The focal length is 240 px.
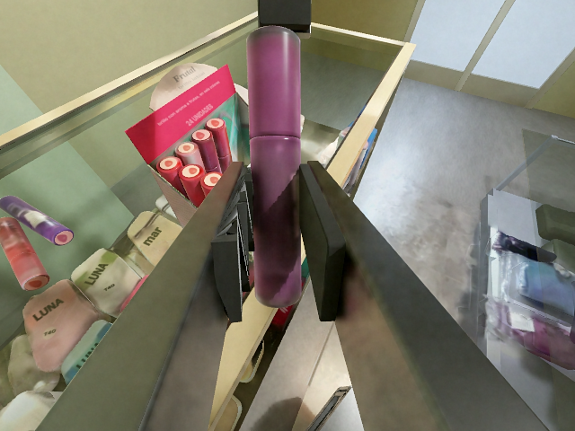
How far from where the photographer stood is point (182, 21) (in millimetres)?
1339

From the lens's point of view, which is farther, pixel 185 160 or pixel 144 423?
pixel 185 160

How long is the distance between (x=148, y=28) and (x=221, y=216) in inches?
63.72

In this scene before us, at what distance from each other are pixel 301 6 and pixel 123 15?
147.6 cm

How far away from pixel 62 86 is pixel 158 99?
4.064 ft

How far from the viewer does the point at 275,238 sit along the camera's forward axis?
0.08 metres

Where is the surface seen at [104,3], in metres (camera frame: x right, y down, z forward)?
(-0.755, -0.878, 1.001)

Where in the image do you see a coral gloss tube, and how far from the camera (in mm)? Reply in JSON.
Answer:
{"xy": [13, 233], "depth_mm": 217}

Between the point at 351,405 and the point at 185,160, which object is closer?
the point at 185,160

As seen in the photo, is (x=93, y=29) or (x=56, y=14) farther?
(x=93, y=29)

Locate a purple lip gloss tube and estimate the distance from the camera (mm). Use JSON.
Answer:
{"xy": [268, 259], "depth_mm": 78}

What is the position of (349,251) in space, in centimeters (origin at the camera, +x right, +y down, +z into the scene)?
(1.0, 0.6, 3.8)

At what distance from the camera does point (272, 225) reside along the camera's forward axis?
7.6 cm

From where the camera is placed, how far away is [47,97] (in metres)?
0.95

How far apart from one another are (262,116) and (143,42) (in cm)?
156.3

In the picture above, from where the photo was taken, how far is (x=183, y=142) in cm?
18.8

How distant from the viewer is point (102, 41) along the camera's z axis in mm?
1047

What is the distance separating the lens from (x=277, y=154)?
0.07m

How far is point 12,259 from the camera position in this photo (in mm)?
202
